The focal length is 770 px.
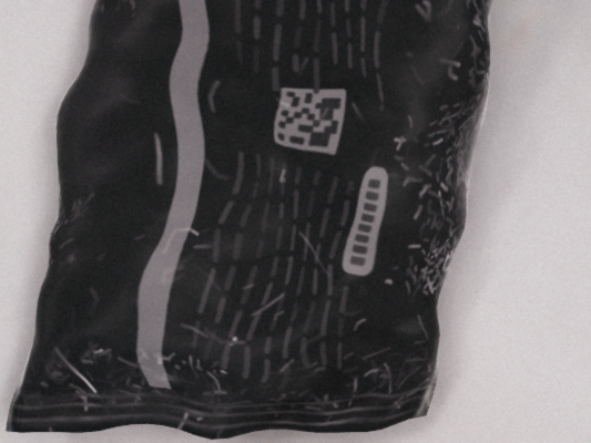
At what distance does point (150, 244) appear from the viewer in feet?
0.464

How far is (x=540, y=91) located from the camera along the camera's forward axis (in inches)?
6.37

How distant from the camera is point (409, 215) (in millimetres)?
141

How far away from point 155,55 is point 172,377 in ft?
0.202

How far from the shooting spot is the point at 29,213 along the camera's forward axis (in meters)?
0.163

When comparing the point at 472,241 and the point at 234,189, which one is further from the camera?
the point at 472,241

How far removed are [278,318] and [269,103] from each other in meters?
0.039

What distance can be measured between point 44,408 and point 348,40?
0.299ft

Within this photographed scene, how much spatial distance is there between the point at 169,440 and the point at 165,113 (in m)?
0.071

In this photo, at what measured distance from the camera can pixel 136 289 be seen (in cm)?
14.1

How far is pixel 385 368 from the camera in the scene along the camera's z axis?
0.153m

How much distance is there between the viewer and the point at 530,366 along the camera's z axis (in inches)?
6.44

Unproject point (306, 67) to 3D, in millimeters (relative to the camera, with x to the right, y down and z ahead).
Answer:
(2, -27, 137)

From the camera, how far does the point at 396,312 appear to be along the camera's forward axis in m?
0.147

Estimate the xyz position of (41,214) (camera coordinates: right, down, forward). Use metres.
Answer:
(-0.054, -0.002, 0.163)

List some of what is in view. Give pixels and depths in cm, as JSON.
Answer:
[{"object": "black packet", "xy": [286, 274], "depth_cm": 14.3}]

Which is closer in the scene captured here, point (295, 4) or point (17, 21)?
point (295, 4)

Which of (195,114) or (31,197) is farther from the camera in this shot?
(31,197)
